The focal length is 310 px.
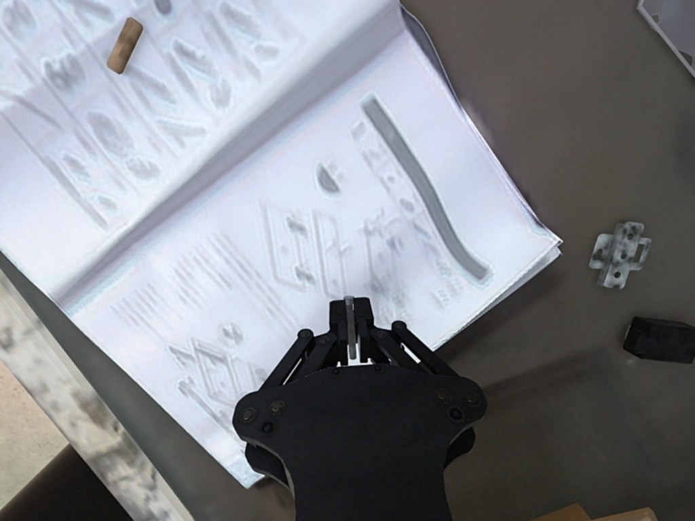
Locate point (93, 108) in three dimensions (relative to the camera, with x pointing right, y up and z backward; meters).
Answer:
(-0.151, 0.091, -0.186)

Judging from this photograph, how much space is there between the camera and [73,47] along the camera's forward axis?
0.179 m

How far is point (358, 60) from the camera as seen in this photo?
187mm

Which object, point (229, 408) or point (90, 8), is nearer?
point (90, 8)

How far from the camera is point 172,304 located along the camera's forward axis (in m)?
0.215

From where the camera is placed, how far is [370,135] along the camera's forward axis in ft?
0.645

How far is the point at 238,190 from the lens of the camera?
200 mm

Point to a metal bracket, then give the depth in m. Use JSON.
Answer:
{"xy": [620, 245], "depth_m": 0.220}

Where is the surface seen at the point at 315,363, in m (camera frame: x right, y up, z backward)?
(-0.014, -0.044, -0.132)

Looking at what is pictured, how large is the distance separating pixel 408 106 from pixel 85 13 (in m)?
0.191

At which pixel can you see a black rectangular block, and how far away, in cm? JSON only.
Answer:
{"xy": [660, 342], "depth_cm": 22.7}

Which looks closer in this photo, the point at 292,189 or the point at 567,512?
the point at 292,189

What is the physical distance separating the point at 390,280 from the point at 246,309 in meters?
0.103

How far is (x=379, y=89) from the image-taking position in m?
0.191

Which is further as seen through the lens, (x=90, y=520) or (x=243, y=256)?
(x=90, y=520)

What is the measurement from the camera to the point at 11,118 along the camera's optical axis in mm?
186

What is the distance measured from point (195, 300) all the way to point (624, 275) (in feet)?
1.000

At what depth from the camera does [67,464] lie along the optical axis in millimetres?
343

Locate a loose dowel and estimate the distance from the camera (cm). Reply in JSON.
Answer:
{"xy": [132, 36], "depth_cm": 17.3}

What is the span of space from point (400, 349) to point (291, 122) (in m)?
0.148
